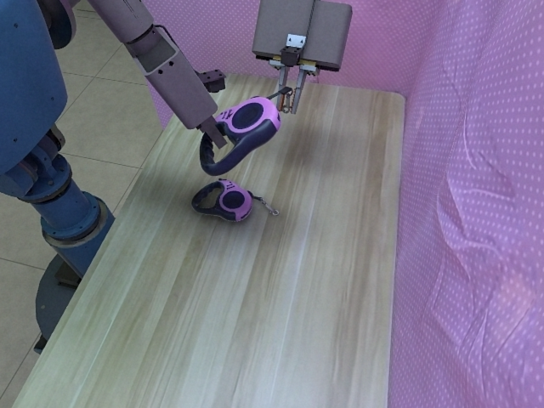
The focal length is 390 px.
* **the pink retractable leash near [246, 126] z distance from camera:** 20.3 inches.
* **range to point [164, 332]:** 28.0 inches.
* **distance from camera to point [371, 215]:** 33.2 inches.
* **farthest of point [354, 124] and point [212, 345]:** Point [354, 124].
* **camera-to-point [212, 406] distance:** 25.1 inches.
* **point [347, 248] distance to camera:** 31.4 inches.
